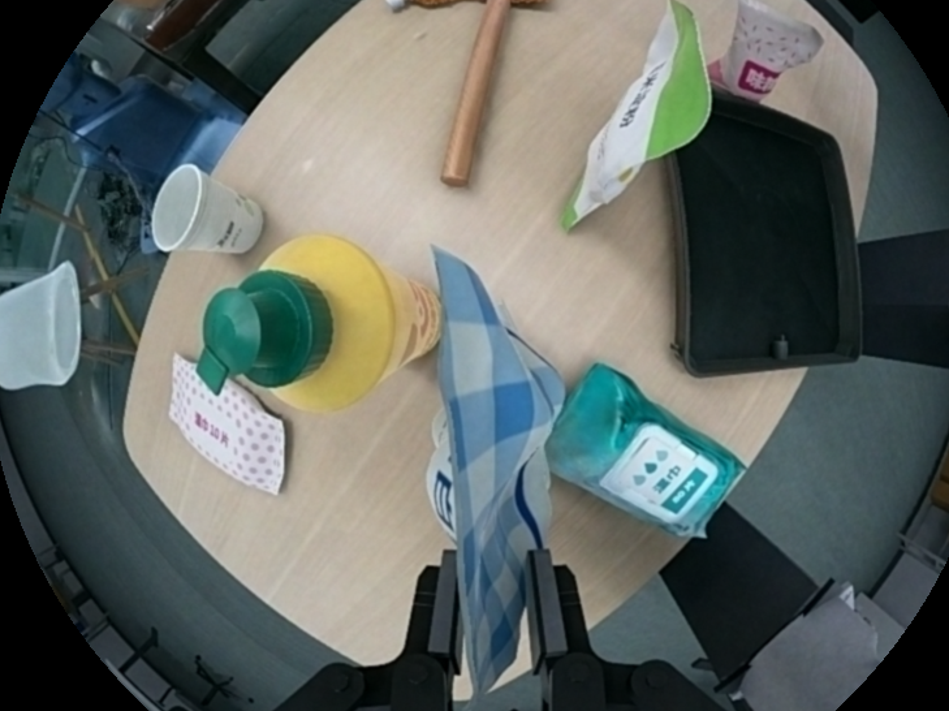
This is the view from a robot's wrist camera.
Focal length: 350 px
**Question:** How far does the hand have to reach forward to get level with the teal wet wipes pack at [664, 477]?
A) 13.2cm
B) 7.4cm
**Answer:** A

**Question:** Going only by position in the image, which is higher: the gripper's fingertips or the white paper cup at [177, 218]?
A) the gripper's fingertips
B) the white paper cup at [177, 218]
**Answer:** B

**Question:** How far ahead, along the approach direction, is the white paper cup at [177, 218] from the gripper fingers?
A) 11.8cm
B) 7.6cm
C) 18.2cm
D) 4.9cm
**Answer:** C

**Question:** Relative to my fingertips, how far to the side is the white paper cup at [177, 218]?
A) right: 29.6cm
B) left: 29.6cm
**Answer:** B

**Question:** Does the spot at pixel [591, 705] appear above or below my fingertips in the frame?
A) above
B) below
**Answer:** B

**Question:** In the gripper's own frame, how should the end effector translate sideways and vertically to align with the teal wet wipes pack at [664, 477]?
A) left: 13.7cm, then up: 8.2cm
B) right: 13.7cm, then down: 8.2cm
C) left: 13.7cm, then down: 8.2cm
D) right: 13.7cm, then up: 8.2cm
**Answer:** B

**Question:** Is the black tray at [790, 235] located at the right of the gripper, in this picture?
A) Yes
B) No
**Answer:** A

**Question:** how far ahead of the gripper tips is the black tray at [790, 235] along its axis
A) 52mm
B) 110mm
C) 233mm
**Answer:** C

